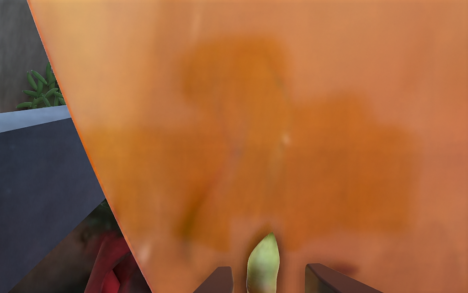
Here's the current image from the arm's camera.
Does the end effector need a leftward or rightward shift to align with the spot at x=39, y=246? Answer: For the spot at x=39, y=246, it's left.
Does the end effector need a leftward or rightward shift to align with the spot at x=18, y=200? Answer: For the spot at x=18, y=200, it's left.
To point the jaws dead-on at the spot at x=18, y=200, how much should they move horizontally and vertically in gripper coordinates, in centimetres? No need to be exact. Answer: The gripper should go 20 centimetres left and 4 centimetres down.
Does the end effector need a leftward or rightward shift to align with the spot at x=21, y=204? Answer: For the spot at x=21, y=204, it's left.
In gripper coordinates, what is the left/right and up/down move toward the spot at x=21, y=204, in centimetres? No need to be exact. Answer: Aligning the claw with the spot at x=21, y=204 in the gripper's own frame takes 20 centimetres left and 5 centimetres down.
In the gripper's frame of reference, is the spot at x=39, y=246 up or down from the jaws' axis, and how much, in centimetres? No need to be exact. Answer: For the arm to point straight at the spot at x=39, y=246, its up/down shift in the end effector's frame is 10 centimetres down.
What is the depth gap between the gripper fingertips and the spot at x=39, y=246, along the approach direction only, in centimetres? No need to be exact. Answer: It's 28 centimetres.
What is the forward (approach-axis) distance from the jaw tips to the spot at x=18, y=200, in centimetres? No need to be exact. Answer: Close to 25 centimetres.
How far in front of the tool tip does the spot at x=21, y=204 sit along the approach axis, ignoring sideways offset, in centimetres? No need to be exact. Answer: 25 centimetres ahead.
